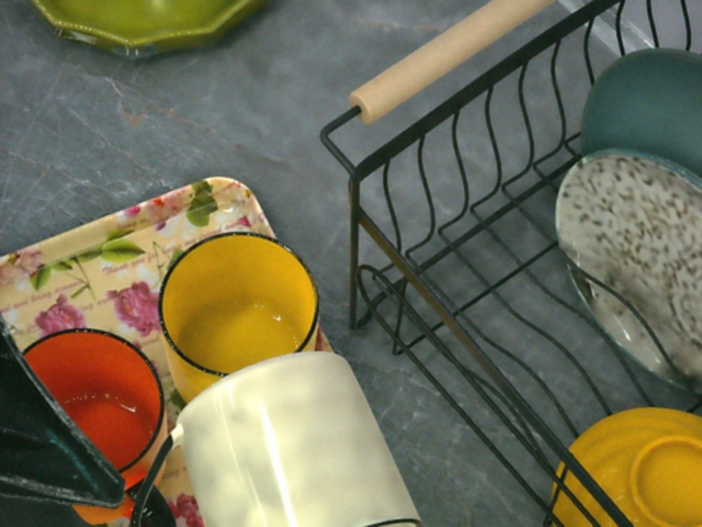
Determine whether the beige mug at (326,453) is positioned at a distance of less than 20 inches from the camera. Nope
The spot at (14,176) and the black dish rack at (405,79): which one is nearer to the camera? The black dish rack at (405,79)
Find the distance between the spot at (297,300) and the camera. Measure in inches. Around 43.0 inches
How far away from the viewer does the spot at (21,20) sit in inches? Around 48.0 inches
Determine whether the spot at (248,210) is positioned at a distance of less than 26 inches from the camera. Nope
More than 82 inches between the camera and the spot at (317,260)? Nope
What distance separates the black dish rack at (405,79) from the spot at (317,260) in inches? Around 8.0 inches
